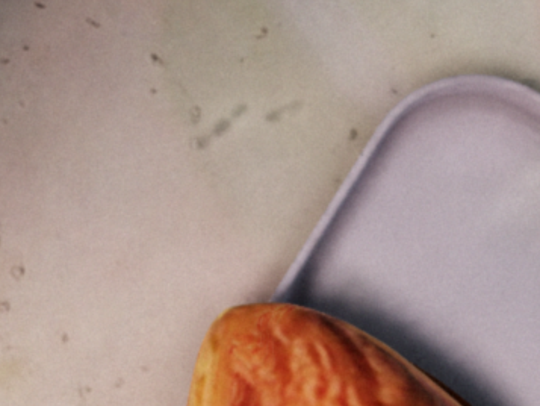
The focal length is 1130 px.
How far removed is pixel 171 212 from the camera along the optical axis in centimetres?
33.3

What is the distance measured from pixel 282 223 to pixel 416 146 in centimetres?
4.7

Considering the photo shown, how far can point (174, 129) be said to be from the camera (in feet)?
1.11

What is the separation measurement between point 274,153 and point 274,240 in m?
0.03

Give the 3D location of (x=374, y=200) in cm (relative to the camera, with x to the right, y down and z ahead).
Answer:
(3.1, -0.1, 33.5)

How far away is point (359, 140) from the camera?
343mm

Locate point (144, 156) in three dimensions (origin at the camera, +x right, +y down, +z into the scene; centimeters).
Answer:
(-3.7, -1.4, 33.7)

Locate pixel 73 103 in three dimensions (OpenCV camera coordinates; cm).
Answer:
(-5.9, -3.0, 33.9)

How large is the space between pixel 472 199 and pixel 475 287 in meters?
0.03

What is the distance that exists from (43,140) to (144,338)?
6.6cm

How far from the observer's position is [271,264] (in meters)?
0.33

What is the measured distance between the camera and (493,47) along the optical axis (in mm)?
353

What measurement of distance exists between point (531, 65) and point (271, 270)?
10.5 cm

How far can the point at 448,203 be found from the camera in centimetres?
33.6

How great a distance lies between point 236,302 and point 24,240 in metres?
0.06

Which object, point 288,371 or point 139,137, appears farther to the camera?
point 139,137

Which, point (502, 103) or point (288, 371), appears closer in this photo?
point (288, 371)

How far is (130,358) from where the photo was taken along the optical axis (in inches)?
12.71

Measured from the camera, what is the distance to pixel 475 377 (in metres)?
0.33

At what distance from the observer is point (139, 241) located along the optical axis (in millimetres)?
331
